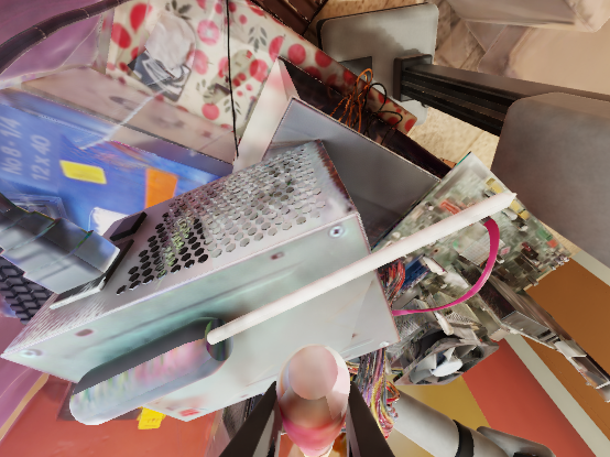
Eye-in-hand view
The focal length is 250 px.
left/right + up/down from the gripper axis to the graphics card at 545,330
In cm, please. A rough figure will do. 19 right, then 6 down
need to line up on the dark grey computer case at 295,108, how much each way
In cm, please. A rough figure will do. 1 left, then 11 up
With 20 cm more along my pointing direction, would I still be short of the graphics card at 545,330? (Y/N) N
